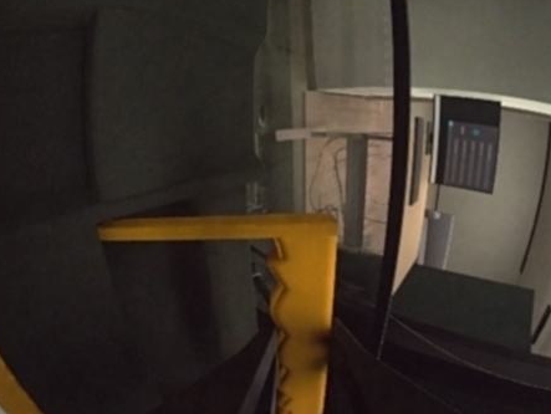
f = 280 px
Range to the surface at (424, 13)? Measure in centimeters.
Maybe 102.0 cm.
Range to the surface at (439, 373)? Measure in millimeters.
Roughly 1079 mm from the viewpoint.
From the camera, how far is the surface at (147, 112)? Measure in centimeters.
8.4 cm or so.
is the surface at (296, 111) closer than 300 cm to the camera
Yes.
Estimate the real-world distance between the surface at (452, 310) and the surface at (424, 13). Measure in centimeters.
Looks like 182.4 cm.
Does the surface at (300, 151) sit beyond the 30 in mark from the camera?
Yes.
